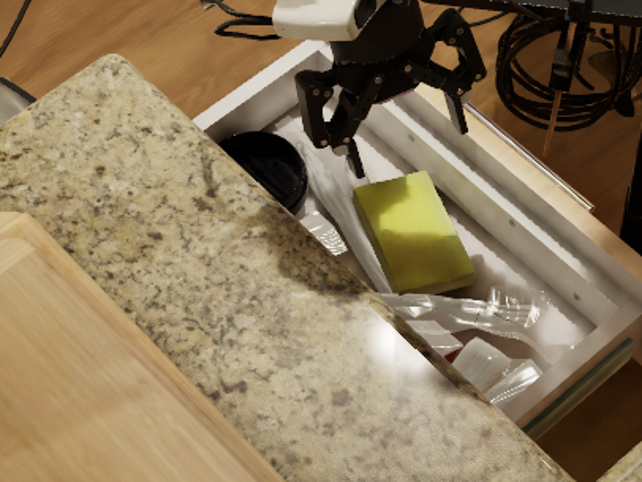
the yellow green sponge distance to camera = 4.6ft
